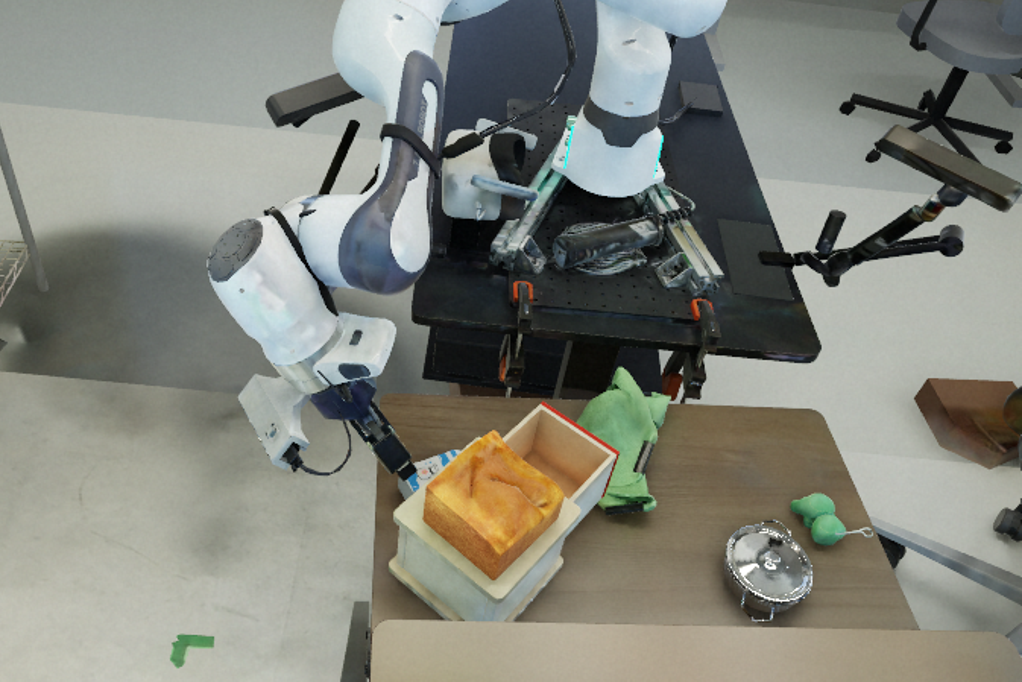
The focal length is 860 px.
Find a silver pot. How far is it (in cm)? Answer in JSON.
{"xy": [769, 608], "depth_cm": 97.6}
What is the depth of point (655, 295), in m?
1.29
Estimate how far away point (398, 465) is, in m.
0.95
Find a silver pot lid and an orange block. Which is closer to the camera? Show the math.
Silver pot lid: pixel (766, 573), depth ≈ 98.8 cm
Orange block: pixel (500, 529), depth ≈ 84.4 cm
Compare the depths: 84.4 < 98.8
Answer: orange block
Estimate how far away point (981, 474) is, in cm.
211.0
